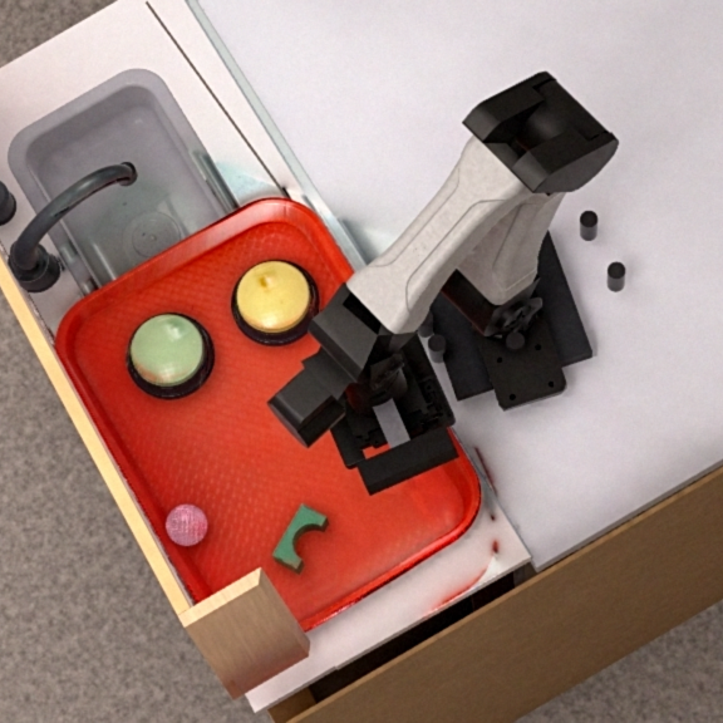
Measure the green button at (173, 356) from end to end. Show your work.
Physical span ≈ 9.0 cm
Endpoints: (125, 356), (214, 356)
Span in pixels = 214 - 125 = 89 px
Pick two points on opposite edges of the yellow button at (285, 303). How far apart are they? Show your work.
Physical span ≈ 9.0 cm
Endpoints: (230, 303), (320, 303)
Span in pixels = 320 - 230 = 90 px
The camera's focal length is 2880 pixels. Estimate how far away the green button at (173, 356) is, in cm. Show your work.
Depth = focal length × physical span / span in pixels = 2880 × 9.0 / 89 = 291.2 cm
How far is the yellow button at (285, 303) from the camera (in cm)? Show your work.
Depth = focal length × physical span / span in pixels = 2880 × 9.0 / 90 = 288.0 cm
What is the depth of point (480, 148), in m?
2.467
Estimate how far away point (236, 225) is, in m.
2.918
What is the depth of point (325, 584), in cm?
281.0
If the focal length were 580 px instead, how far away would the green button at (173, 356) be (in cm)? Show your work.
Depth = focal length × physical span / span in pixels = 580 × 9.0 / 89 = 58.7 cm
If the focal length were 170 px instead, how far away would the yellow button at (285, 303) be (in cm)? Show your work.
Depth = focal length × physical span / span in pixels = 170 × 9.0 / 90 = 17.0 cm
